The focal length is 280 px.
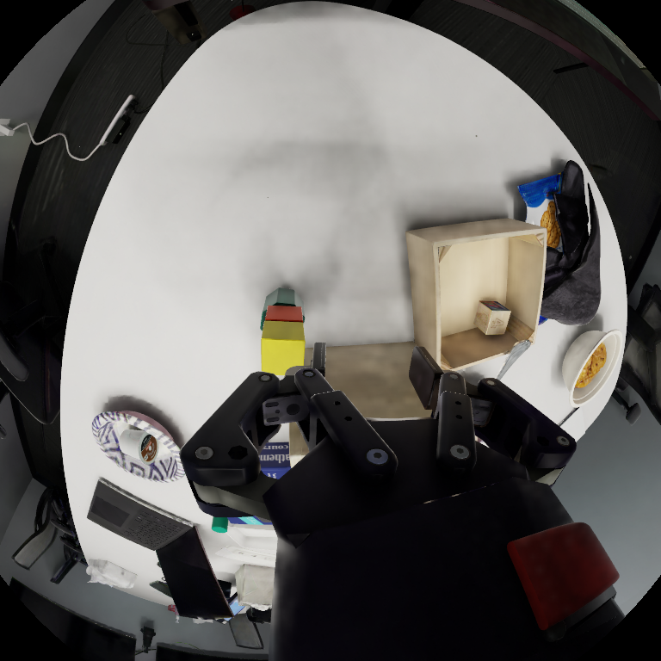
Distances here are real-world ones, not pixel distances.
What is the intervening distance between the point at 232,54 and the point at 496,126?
267 millimetres

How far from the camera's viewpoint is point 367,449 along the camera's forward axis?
0.073 meters

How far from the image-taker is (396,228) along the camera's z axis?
25.2 centimetres

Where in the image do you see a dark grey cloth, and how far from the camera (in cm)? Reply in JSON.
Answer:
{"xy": [565, 273], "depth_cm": 25.5}

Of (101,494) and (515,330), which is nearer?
(515,330)

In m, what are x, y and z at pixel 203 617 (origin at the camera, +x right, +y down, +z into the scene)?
(-0.303, 0.686, 0.374)

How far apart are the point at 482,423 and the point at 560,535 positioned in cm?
10.3

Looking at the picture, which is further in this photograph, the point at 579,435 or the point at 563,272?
the point at 579,435

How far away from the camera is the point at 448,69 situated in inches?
6.94

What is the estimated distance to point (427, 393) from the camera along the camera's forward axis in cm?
13.7

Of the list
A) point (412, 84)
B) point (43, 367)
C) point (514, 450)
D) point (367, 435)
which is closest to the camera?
point (367, 435)

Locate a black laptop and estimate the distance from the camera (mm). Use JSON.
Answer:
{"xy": [205, 596], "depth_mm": 391}

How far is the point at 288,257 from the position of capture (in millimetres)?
254

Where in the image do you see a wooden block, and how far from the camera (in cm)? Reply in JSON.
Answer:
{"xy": [486, 315], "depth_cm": 27.9}

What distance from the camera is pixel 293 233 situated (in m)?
0.244

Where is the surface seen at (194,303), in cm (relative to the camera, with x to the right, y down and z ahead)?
(-13.6, -2.7, 26.2)

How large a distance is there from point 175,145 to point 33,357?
97.5 cm

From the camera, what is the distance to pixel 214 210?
0.224 meters

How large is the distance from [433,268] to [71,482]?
0.833 metres

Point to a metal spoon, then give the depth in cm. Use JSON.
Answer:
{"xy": [525, 345], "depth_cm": 23.3}

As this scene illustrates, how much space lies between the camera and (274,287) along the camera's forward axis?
10.44 inches
